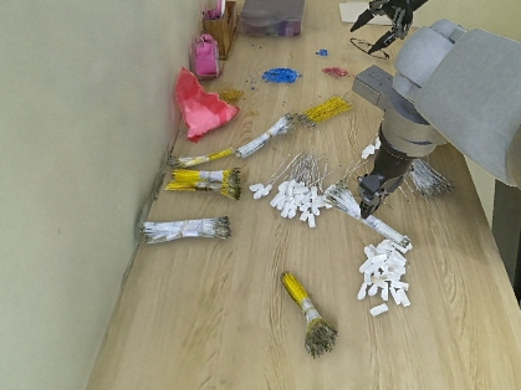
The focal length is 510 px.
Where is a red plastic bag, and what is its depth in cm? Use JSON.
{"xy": [203, 117], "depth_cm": 108.2}
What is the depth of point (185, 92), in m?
1.065
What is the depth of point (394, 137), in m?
0.624
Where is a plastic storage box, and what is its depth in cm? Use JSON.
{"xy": [266, 26], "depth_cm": 144.3}
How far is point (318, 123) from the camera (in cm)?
111.9
